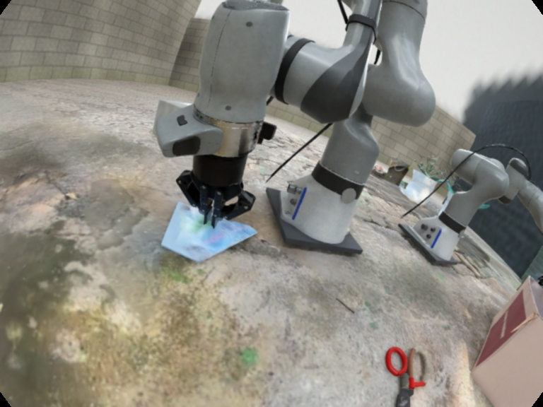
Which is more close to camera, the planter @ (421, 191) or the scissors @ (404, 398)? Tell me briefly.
the scissors
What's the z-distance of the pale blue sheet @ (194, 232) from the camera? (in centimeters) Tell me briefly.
Approximately 38.1 centimetres.
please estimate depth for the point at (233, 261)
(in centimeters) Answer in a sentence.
I'd say 35.9 centimetres.
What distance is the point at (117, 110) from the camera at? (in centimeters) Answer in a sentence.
It's roughly 102.4 centimetres from the lens.
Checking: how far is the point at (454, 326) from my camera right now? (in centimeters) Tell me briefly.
Maybe 34.6 centimetres.
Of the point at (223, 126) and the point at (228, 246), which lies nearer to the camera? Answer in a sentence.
It looks like the point at (223, 126) is nearer.
